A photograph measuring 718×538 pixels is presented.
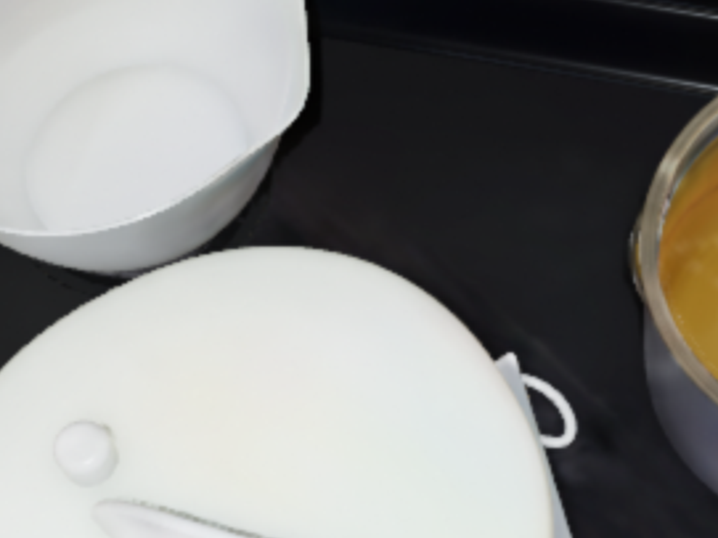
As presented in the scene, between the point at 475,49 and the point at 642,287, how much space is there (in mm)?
291

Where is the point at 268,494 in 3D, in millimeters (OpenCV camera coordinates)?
(-36, 91, 744)

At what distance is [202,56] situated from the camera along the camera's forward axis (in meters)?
1.148

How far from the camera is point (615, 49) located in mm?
1131

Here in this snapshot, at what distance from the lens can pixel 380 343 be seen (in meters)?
0.780

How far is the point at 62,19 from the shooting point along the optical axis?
1.143 metres

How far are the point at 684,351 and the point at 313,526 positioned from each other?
9.24 inches

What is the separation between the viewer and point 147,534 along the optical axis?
0.723 m

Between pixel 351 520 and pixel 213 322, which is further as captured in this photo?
pixel 213 322

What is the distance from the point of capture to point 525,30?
3.755 ft

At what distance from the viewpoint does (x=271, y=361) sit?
30.52 inches

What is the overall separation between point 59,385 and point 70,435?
4.5cm

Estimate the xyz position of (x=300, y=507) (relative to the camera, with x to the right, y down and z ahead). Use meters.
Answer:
(-0.023, 0.096, 0.741)

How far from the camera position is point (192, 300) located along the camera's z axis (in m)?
0.801

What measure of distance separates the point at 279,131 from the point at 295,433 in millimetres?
259
